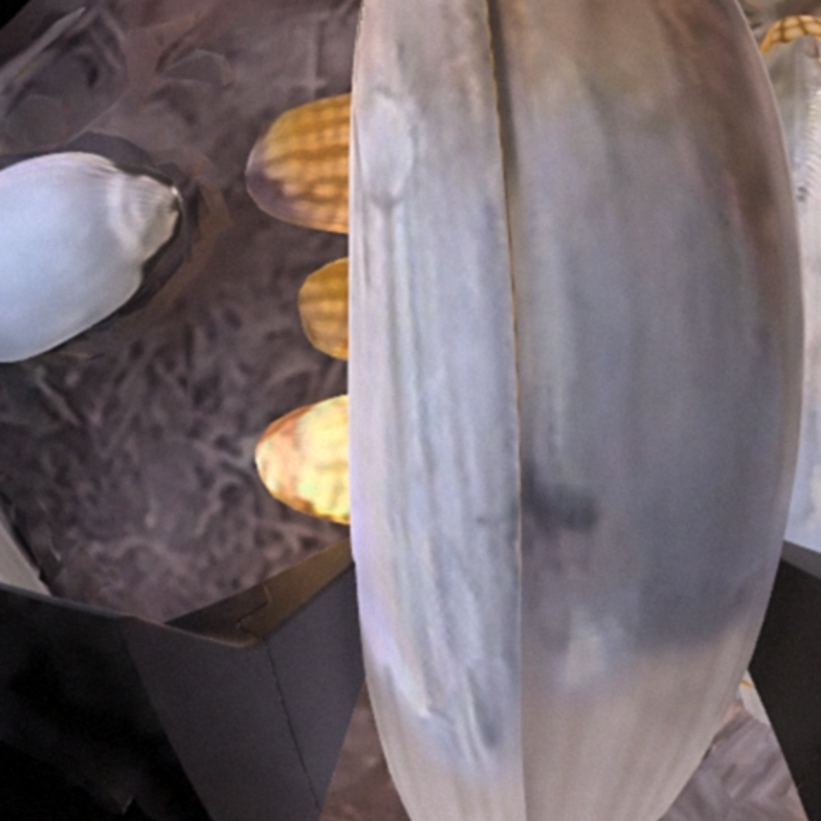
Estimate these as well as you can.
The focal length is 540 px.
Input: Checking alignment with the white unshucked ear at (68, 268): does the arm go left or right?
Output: left
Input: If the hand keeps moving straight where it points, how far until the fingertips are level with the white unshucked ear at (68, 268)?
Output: 1.3 cm
